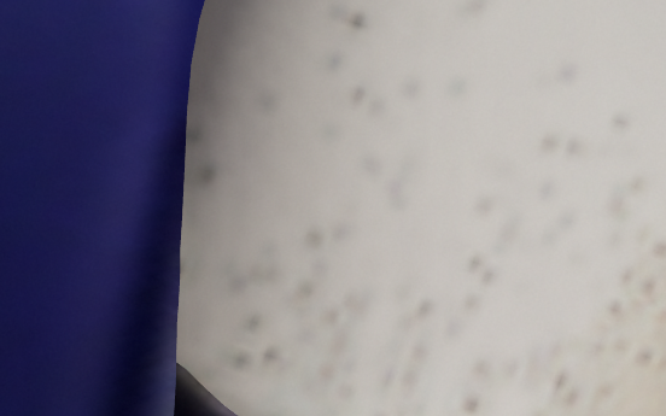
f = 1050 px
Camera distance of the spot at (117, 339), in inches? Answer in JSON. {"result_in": 4.8}
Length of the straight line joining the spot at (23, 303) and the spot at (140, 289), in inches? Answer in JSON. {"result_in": 0.5}
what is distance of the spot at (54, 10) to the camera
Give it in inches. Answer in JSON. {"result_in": 4.7}
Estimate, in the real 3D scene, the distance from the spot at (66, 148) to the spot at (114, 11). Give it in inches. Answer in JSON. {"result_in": 0.7}
